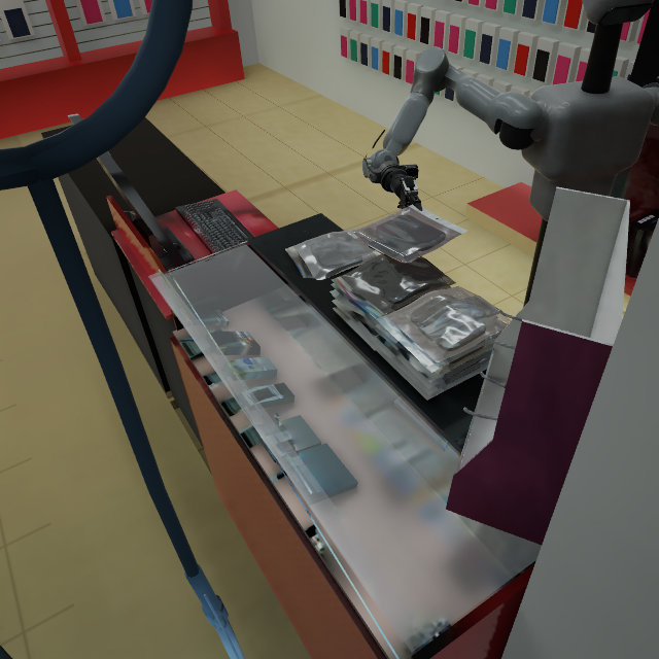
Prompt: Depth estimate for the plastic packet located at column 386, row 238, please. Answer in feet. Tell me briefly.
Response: Looks like 4.5 feet.

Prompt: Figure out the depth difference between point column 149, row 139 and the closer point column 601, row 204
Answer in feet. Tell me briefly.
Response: About 6.2 feet further away.

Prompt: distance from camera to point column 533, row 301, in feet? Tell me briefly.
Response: 3.6 feet.

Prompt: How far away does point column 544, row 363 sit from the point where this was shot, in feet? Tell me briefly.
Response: Approximately 2.4 feet.

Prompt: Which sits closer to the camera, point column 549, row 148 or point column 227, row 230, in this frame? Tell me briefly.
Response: Point column 549, row 148, I think.

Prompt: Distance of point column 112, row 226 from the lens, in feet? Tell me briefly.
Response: I'd say 7.4 feet.

